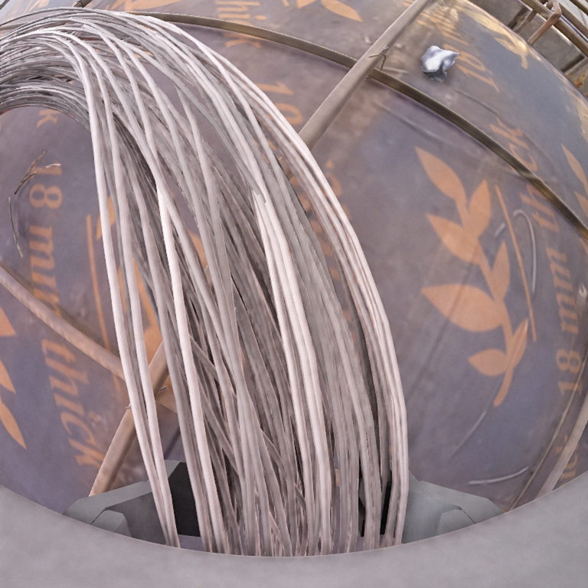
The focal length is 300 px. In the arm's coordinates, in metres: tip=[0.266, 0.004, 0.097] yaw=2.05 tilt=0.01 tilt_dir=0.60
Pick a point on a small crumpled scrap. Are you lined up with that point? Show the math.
Small crumpled scrap: pixel (432, 64)
Where the gripper would land: (282, 406)
Gap right in the image ≈ 0.111 m
Gap up in the image ≈ 0.240 m
Image right, in the arm's axes = (cos(yaw), sin(yaw)) = (cos(2.05), sin(2.05)) = (-0.461, 0.887)
Image up, in the arm's axes = (-sin(yaw), cos(yaw)) = (-0.887, -0.461)
Move = gap right × image right + gap up × image up = 0.111 × (-0.461, 0.887) + 0.240 × (-0.887, -0.461) = (-0.264, -0.012) m
Goal = tip + move = (0.266, 0.004) + (-0.264, -0.012) = (0.002, -0.008) m
Distance to move = √((-0.264)² + (-0.012)²) = 0.264 m
Lined up (within 0.02 m)? 0.264 ≥ 0.02, so no
